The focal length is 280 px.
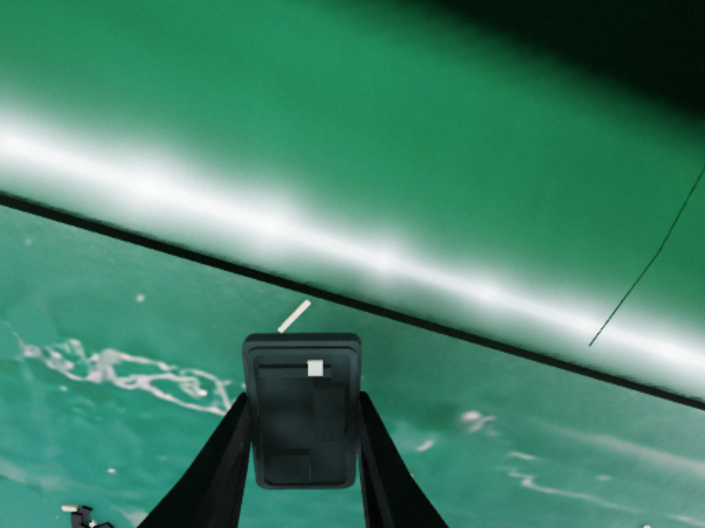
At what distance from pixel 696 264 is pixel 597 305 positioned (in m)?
0.053

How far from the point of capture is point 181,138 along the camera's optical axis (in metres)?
0.119

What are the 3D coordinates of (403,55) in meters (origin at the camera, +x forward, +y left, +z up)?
(0.123, -0.020, 0.091)

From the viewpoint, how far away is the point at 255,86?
118 millimetres

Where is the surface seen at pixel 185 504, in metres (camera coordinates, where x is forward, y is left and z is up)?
(0.057, 0.037, -0.052)

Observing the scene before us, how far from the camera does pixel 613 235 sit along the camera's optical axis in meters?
0.165

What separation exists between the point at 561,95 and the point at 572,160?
1.22 inches

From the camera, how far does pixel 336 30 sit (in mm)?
116

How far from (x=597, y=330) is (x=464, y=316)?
81 millimetres

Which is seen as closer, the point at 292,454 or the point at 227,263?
the point at 292,454

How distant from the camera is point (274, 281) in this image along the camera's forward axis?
0.461 feet

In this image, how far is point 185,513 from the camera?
0.055 metres

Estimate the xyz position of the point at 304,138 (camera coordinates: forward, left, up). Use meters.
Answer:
(0.128, 0.024, 0.059)

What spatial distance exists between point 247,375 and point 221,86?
0.122m

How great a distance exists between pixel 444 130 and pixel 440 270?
70 mm

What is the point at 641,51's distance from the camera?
13.7cm

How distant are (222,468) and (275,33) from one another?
0.518 ft

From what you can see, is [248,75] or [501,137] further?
[501,137]

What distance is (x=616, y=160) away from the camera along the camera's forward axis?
15.2 cm

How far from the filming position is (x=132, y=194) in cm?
12.4

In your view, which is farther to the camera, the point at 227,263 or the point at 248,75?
the point at 227,263
